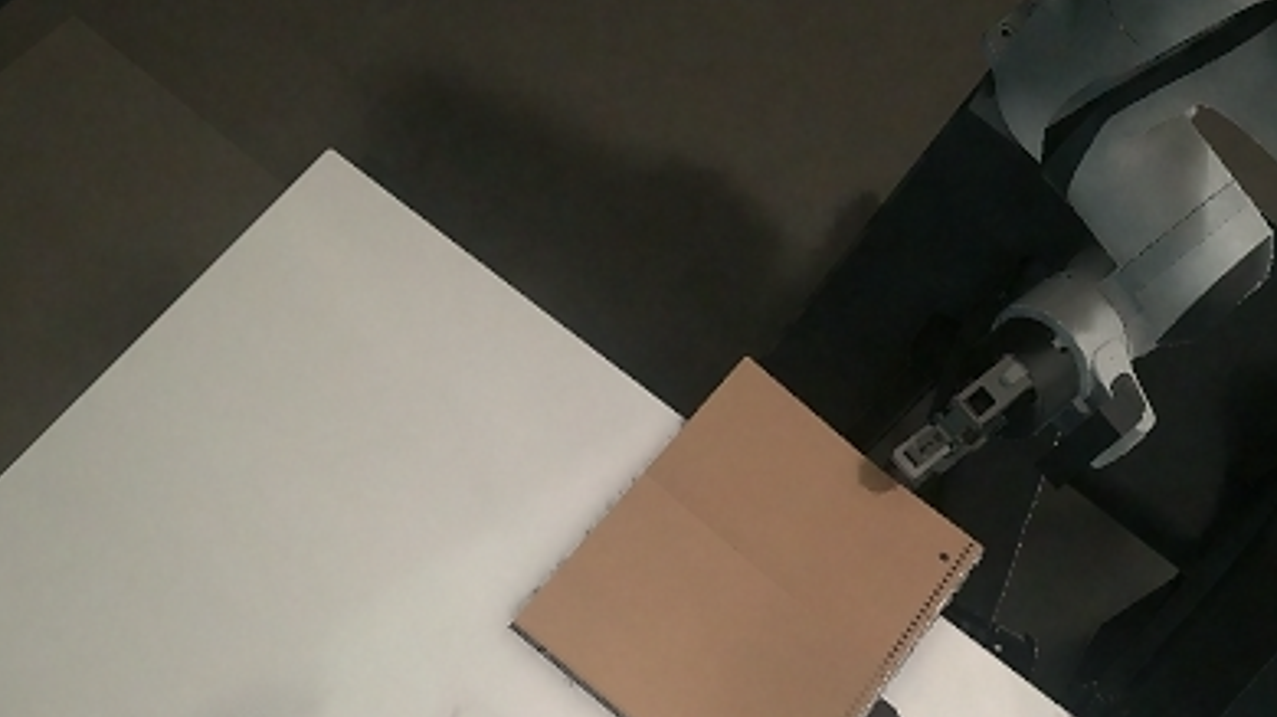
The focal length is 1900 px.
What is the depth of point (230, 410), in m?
1.109
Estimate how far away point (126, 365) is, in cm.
109.4
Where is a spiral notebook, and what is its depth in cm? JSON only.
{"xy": [794, 558], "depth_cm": 120.8}
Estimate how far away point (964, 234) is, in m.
1.622
